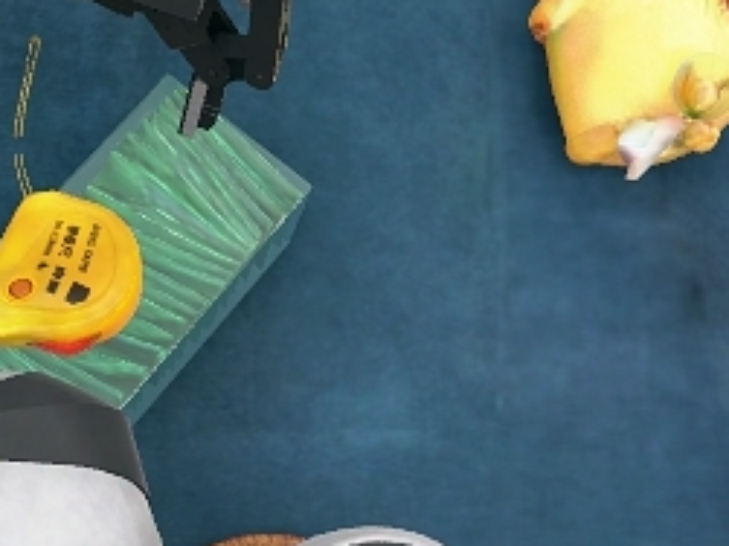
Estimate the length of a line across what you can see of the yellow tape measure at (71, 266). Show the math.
Physical size ≈ 7.4 cm
Opposite edges: (31, 348), (102, 206)
Size in pixels = sqrt((102 - 31)^2 + (348 - 206)^2) = 159 px
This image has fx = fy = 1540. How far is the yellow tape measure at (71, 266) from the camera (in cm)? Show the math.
Depth = focal length * physical size / size in pixels = 1540 * 7.4 / 159 = 71.7 cm
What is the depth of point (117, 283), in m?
0.717
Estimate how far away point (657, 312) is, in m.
0.934
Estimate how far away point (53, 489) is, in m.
0.439
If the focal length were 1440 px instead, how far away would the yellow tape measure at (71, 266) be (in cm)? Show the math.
Depth = focal length * physical size / size in pixels = 1440 * 7.4 / 159 = 67.0 cm
